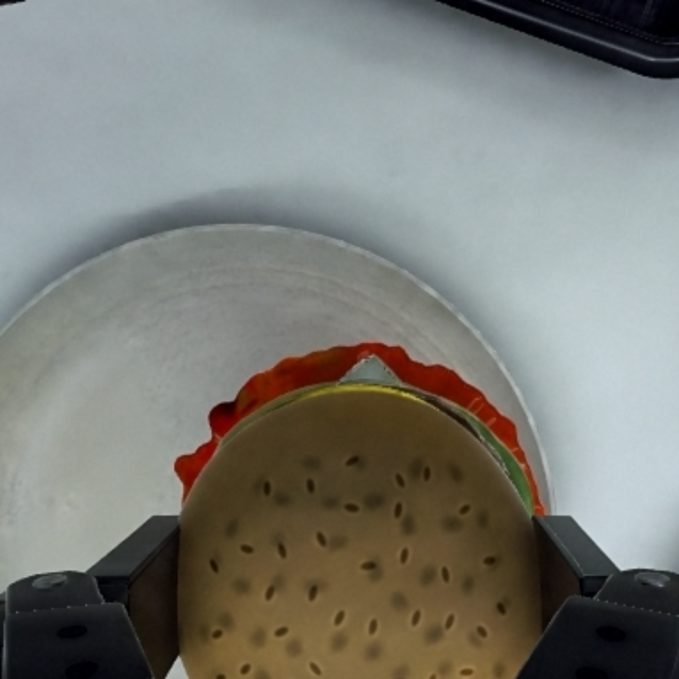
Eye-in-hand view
- How far does the spot at pixel (438, 221) lie from the point of view of this shot in mm?
- It's 352mm away.
- The spot at pixel (569, 407) — depth in mm?
- I'd estimate 354mm.
- distance from camera to the spot at pixel (448, 329) in mm?
- About 331mm from the camera.
- What is the distance between the camera and the spot at pixel (534, 317) in mm?
- About 353mm from the camera.
